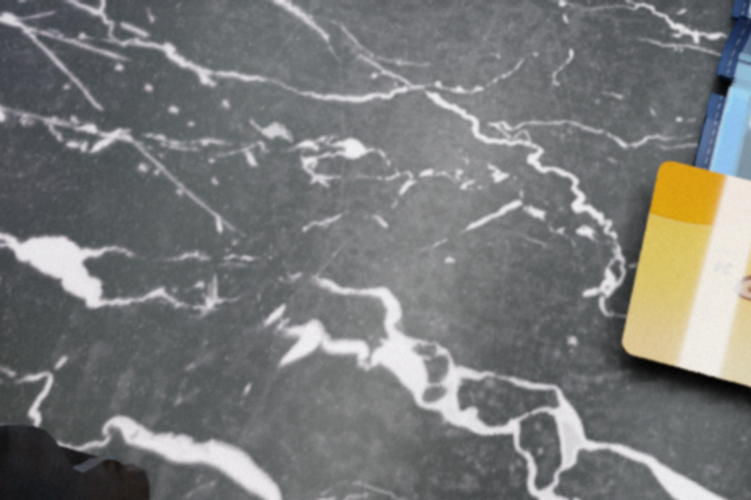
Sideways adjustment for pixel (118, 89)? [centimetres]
9.5 cm left.
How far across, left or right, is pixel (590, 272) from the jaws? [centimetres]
3.9 cm right.
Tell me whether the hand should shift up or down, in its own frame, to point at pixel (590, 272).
Down.
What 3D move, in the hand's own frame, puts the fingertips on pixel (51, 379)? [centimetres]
10.2 cm left, 4.3 cm down, 9.9 cm forward.
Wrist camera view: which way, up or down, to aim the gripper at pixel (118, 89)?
Up.
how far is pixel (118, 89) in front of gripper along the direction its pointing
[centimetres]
About 15.2 cm.
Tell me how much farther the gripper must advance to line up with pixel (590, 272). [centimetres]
About 11.9 cm.
